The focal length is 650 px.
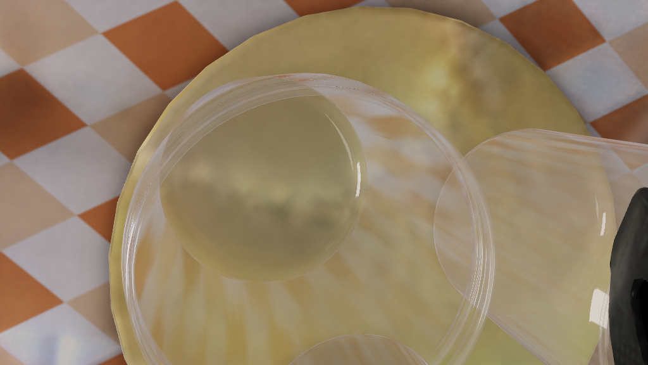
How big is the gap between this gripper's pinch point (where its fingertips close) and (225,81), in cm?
16.9

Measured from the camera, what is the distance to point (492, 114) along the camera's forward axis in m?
0.27

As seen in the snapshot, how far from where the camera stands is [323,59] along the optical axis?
25.5 cm

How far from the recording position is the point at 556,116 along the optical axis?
10.87 inches

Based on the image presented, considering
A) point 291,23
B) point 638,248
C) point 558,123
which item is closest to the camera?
point 638,248

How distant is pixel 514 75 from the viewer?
0.27m

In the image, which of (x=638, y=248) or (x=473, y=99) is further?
(x=473, y=99)

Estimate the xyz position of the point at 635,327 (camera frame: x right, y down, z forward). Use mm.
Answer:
(40, 19, 83)

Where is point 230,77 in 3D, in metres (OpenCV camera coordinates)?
(-0.036, -0.040, 0.250)

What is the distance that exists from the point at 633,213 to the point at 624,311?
13 millimetres

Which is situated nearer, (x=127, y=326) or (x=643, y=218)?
(x=643, y=218)

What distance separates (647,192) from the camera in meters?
0.09

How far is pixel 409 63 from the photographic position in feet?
0.86

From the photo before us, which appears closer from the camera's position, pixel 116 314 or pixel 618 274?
pixel 618 274

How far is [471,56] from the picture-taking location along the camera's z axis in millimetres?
266

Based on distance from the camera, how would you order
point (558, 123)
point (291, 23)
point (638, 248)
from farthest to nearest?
point (558, 123), point (291, 23), point (638, 248)

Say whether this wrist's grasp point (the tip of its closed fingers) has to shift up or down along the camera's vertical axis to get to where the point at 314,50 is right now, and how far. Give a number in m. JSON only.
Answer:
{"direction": "up", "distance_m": 0.058}

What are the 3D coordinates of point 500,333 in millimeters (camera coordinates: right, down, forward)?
(78, 67, 287)

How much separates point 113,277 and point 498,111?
170mm

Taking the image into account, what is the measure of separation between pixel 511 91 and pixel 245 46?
11.1 cm

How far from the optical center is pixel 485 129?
0.891 feet

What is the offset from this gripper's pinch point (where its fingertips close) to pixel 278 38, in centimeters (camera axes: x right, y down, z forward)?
(-1.0, -6.1, 16.1)

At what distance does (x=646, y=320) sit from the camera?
0.280ft

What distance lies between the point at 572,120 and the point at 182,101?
0.16 m

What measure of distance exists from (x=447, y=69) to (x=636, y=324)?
0.19 metres

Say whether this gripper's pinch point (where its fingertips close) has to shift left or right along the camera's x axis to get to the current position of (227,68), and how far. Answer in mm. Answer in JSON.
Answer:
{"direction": "left", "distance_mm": 30}

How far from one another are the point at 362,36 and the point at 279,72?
0.118 ft
